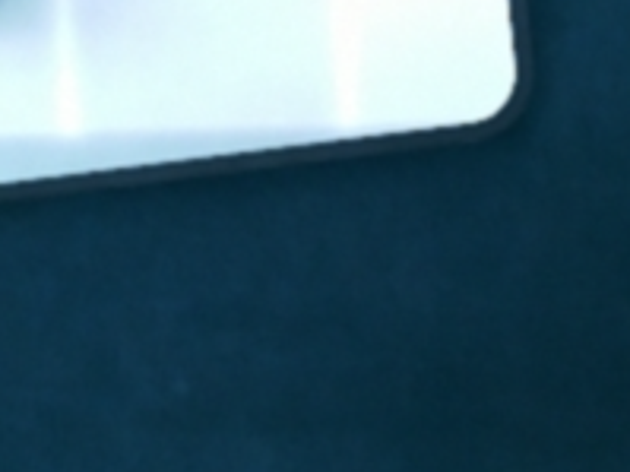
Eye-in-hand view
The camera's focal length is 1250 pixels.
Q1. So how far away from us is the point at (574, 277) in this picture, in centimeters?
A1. 29.1 cm or so.

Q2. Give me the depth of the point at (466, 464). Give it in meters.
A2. I'd say 0.297 m.

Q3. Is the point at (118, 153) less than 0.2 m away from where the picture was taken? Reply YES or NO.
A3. NO

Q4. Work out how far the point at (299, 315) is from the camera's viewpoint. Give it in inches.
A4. Roughly 11.6 in.

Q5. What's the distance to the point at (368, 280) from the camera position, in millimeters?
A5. Roughly 293 mm from the viewpoint.

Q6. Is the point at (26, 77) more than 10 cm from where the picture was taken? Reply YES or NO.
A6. YES

